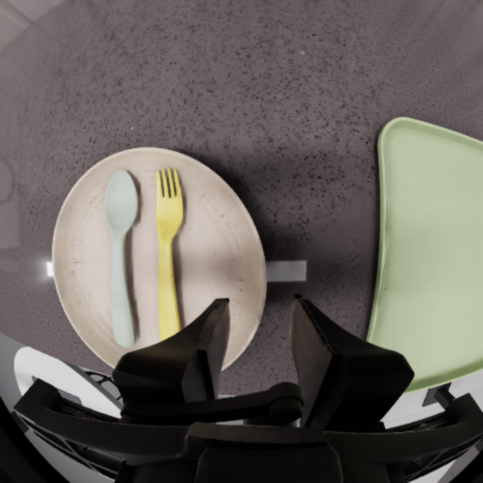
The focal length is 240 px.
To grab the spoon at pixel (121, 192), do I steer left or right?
left

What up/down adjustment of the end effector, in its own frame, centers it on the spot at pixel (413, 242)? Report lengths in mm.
27 up

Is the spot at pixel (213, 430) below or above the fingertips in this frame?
below

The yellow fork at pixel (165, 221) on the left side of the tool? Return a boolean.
true

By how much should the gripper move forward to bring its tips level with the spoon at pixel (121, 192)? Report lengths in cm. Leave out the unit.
7.0

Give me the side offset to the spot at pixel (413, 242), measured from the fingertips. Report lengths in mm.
136 to the right

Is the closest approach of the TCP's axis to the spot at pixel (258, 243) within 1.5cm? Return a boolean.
false

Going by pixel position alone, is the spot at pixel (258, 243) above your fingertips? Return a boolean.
true

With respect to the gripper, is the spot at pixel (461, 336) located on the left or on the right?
right

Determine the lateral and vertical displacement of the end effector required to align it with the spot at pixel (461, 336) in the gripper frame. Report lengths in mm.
234 to the right, 73 down

